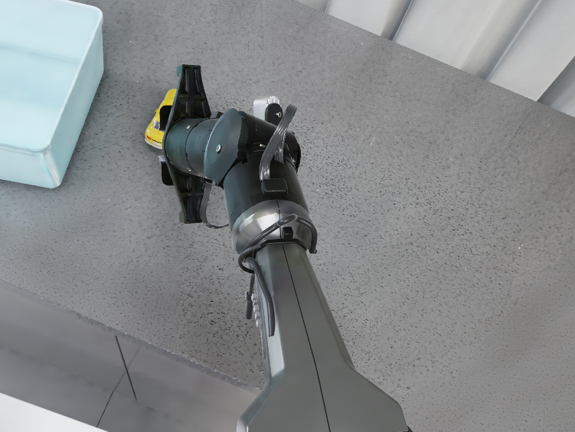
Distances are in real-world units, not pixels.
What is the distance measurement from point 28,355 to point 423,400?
99.2 cm

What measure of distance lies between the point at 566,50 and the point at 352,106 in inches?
13.69

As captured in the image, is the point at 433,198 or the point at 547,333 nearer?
the point at 547,333

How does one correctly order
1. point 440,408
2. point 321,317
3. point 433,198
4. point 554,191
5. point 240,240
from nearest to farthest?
point 321,317
point 240,240
point 440,408
point 433,198
point 554,191

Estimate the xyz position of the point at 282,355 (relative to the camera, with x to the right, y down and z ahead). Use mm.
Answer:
(-3, 72, 265)

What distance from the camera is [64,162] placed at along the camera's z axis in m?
0.65

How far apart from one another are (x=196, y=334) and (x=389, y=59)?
1.929 ft

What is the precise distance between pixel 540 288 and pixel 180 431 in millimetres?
980

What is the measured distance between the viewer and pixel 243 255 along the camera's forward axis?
0.32 m

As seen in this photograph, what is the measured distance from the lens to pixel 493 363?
2.186 ft

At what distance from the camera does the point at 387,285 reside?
689 mm

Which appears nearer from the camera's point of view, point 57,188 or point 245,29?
point 57,188

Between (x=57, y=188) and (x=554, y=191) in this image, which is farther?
(x=554, y=191)

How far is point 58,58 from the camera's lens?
29.62 inches

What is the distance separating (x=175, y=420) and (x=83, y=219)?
867 mm

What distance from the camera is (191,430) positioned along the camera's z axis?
132.8 cm

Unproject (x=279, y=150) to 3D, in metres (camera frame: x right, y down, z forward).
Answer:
(-0.005, -0.047, 0.363)

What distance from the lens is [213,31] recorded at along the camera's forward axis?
849 mm

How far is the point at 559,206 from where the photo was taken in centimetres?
81.9

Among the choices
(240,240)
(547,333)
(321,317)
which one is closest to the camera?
(321,317)

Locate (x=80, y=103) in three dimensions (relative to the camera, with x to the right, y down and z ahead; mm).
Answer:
(-271, -147, 670)

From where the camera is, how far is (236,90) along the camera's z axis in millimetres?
798

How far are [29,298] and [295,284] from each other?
44.8 centimetres
